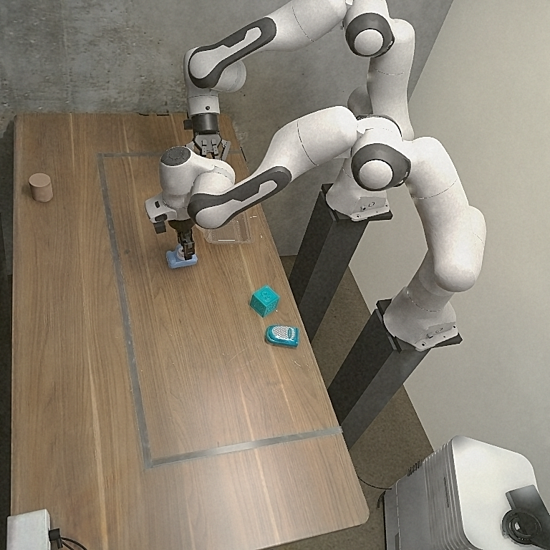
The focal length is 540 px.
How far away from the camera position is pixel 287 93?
2042mm

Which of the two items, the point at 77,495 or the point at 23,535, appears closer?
the point at 23,535

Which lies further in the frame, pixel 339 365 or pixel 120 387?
pixel 339 365

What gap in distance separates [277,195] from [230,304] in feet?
3.506

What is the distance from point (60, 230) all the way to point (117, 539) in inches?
33.54

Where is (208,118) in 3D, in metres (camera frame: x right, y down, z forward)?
(-0.183, -0.433, 1.497)

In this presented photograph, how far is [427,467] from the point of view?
1802 mm

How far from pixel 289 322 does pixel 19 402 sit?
69.2 cm

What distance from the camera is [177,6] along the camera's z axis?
1.687 metres

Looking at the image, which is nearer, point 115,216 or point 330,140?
point 330,140

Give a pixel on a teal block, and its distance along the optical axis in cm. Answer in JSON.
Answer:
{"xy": [265, 296], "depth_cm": 146.7}

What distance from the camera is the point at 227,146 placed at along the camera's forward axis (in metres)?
1.549

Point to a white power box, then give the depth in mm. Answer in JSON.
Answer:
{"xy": [22, 537], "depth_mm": 1010}

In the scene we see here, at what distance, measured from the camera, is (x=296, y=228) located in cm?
267.4

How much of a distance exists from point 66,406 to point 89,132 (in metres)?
0.989

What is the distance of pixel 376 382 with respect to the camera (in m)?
1.670

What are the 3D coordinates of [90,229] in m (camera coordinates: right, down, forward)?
(-0.532, -0.131, 1.561)

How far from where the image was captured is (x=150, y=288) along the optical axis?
147.3 centimetres

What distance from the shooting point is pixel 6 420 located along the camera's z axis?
150.3 cm
